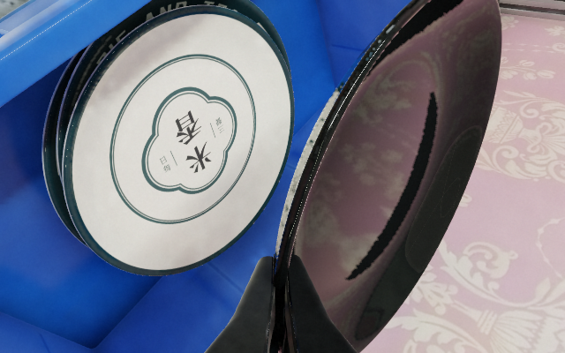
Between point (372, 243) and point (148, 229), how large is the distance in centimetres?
15.1

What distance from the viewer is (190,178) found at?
0.867 ft

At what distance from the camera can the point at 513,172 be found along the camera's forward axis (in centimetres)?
48.3

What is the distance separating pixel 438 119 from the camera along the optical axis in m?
0.176

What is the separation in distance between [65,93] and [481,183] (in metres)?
0.473

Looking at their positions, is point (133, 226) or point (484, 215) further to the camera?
point (484, 215)

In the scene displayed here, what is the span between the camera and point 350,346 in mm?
68

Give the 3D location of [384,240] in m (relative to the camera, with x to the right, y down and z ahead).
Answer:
(0.050, 0.031, 0.183)

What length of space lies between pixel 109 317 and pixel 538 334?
386 millimetres

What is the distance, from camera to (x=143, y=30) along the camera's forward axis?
0.615ft

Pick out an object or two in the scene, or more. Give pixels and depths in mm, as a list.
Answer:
- white plate [162, 172]: 244 mm

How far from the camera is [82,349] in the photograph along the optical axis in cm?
28.1

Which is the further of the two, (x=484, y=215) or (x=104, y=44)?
(x=484, y=215)

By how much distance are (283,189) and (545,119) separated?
1.387ft

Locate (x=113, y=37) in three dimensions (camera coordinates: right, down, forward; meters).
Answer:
(-0.084, -0.069, 0.186)

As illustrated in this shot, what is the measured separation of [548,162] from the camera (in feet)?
1.578

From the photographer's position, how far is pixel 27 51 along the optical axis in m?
0.113

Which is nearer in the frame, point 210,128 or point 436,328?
point 210,128
